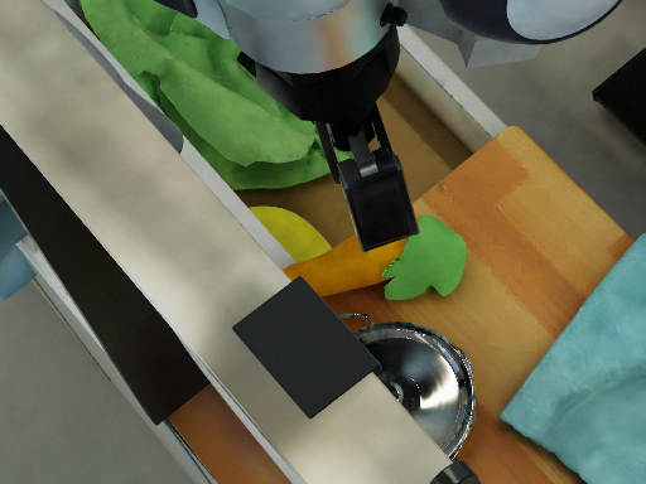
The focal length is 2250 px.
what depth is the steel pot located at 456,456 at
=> 1.29 meters
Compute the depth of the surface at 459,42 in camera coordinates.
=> 1.10 meters
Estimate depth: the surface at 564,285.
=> 1.36 meters
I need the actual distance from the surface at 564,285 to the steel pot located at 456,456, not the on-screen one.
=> 0.14 meters
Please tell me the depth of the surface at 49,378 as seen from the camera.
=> 2.04 meters
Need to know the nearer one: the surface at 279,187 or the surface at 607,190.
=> The surface at 279,187
